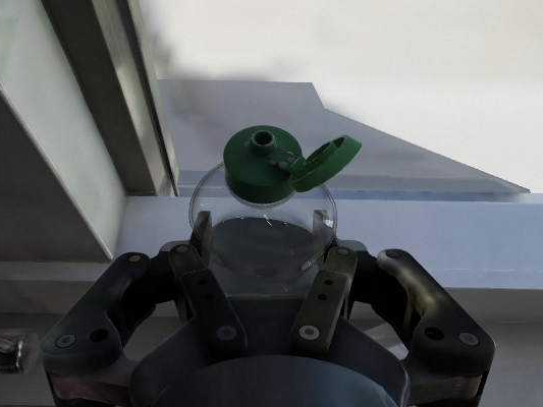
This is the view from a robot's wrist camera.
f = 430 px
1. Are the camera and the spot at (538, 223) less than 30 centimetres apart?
No
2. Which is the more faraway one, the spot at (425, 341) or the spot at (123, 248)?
The spot at (123, 248)
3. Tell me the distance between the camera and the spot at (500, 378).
Approx. 48.0 centimetres
